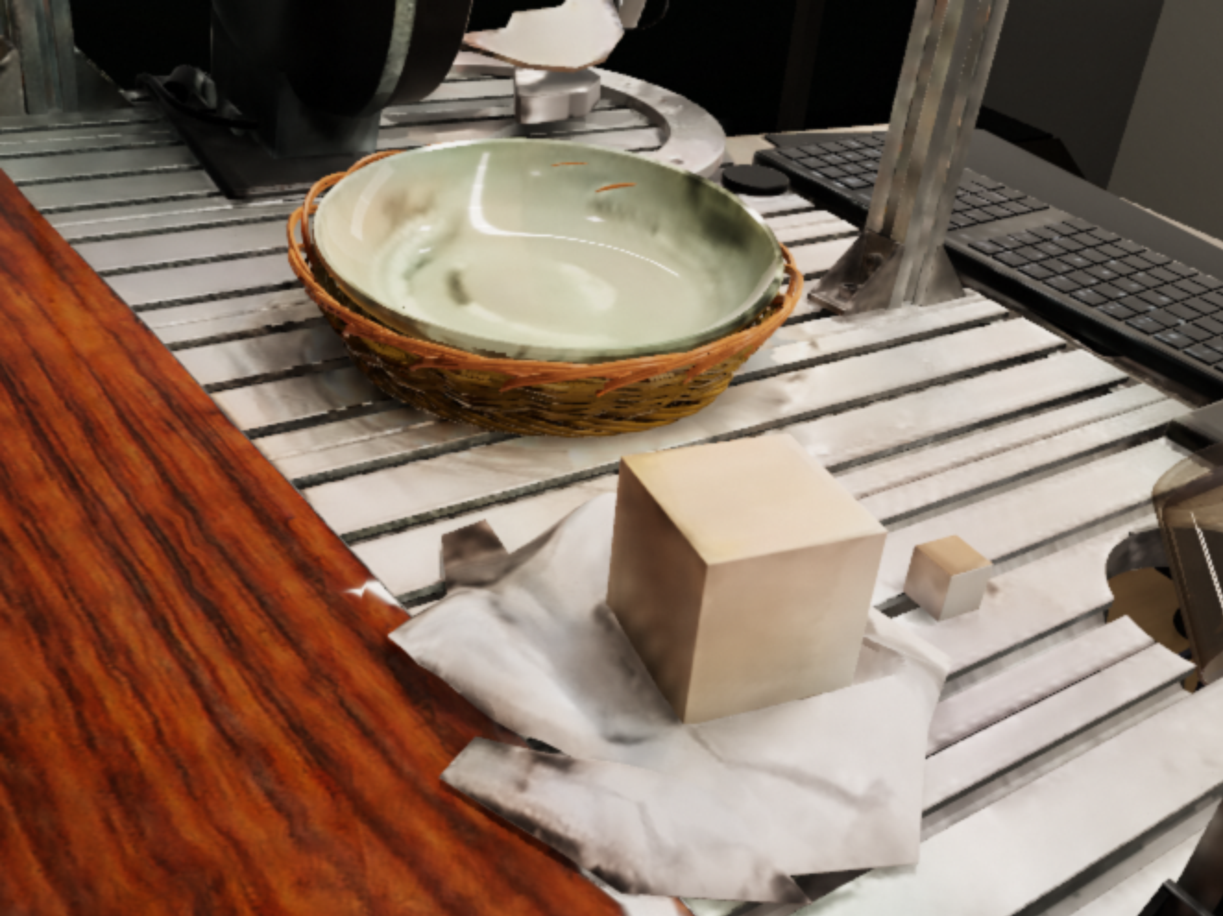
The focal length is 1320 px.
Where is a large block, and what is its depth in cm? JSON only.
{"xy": [732, 543], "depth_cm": 37.0}
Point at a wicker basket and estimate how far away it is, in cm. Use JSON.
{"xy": [697, 372], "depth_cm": 51.4}
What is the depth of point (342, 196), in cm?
57.7
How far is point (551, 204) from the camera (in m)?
0.649
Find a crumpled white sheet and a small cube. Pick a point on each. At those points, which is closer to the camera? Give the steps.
Crumpled white sheet: pixel (837, 809), depth ~ 36.8 cm
Small cube: pixel (956, 590), depth ~ 45.3 cm
Comparison: 36.8 < 45.3
Closer to the camera: crumpled white sheet
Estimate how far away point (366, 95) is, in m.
0.699
